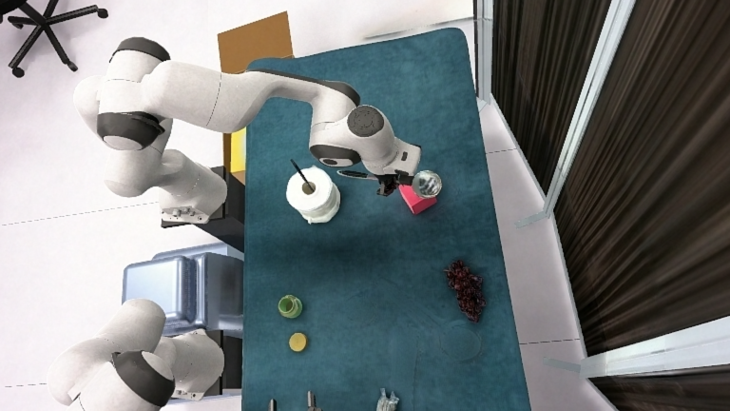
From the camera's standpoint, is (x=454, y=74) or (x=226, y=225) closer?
(x=454, y=74)

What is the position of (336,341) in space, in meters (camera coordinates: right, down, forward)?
(-0.077, 0.358, 1.362)

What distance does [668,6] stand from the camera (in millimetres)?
791

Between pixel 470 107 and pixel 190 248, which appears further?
pixel 190 248

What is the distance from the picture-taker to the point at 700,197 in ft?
2.586

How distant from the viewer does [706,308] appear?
2.713 feet

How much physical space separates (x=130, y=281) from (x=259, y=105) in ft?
2.728

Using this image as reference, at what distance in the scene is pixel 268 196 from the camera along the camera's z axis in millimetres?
1549

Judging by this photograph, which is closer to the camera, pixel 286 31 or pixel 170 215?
pixel 170 215

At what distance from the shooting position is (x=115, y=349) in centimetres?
90.6

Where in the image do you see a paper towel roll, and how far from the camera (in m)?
[303, 198], 1.411 m

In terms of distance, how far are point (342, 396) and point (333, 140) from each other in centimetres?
67.4

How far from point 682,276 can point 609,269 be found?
1.503 ft

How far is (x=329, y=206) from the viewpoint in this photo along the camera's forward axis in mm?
1434

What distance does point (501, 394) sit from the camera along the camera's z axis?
123.6 cm

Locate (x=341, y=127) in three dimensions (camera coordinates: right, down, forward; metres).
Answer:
(-0.046, -0.153, 1.021)

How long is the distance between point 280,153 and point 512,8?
32.36 inches

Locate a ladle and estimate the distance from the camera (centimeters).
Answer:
(422, 185), 130.4 centimeters

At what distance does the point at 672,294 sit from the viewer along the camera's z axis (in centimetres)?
95.8
